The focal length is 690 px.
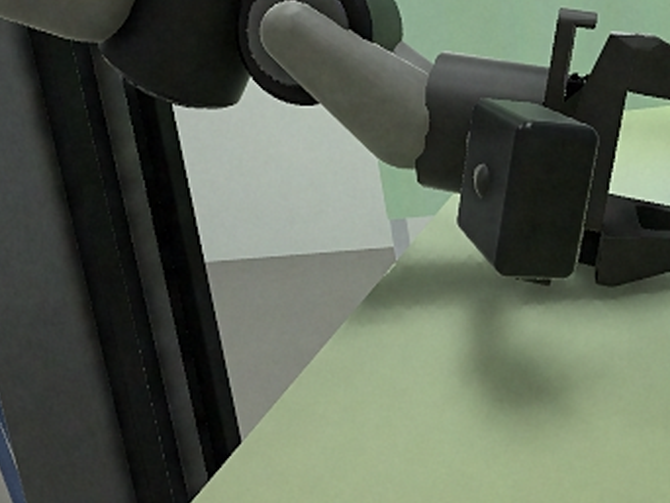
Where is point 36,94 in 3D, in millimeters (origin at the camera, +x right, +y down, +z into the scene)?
(-169, -93, 413)

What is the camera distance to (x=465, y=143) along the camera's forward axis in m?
0.25

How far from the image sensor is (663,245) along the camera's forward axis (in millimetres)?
237

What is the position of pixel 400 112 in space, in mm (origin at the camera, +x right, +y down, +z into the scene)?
(25, -53, 251)

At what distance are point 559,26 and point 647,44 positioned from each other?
0.098 feet

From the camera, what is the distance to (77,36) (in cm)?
28.3

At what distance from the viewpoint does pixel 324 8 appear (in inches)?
9.91

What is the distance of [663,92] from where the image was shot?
217 mm

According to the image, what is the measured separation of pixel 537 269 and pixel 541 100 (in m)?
0.09

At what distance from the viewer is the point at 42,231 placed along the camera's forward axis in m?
0.44

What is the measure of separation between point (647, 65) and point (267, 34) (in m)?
0.14

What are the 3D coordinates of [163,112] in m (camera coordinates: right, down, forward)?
(-0.112, -0.096, 0.472)

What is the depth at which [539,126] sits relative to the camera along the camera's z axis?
0.16 meters

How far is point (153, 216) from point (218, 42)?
22.8 centimetres

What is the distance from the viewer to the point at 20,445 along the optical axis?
514mm

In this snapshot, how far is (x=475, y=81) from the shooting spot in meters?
0.25

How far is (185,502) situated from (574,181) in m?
0.43
